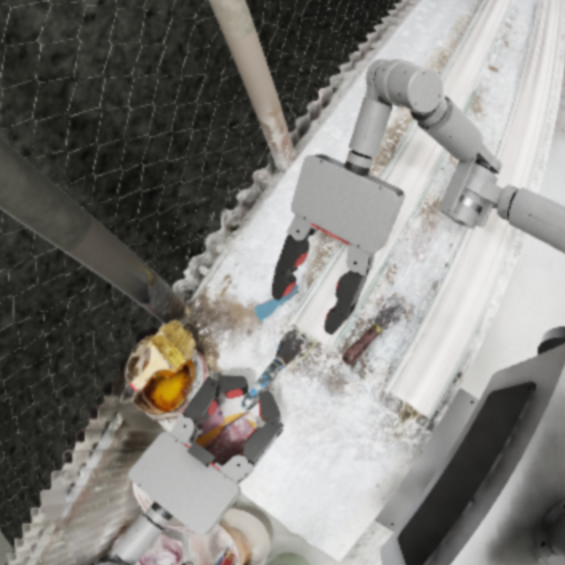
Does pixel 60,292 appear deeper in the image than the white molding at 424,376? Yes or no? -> yes
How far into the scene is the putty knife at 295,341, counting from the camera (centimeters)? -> approx. 72.2 cm
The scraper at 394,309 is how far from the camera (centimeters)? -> approx. 79.6 cm
